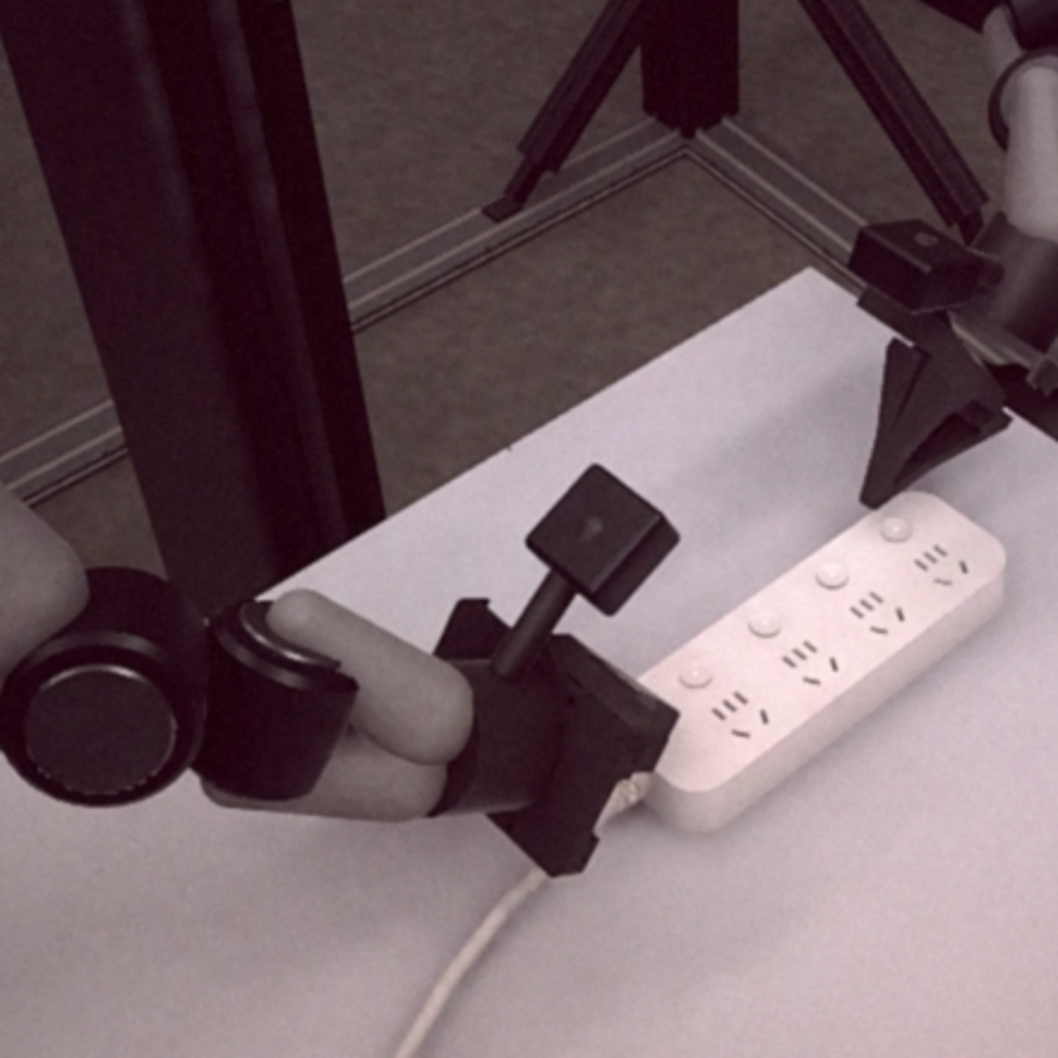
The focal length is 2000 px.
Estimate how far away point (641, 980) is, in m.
0.80
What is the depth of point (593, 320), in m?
2.07
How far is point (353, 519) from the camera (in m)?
1.27
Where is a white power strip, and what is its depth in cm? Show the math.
Position in the image: (792, 648)
Edge pixels: (750, 600), (850, 729)
Apparent size = √((850 - 750)² + (729 - 600)²) = 163 px
Real size ≈ 7.3 cm
Distance from the camera = focal length × real size / apparent size = 2000 × 7.3 / 163 = 89.6 cm
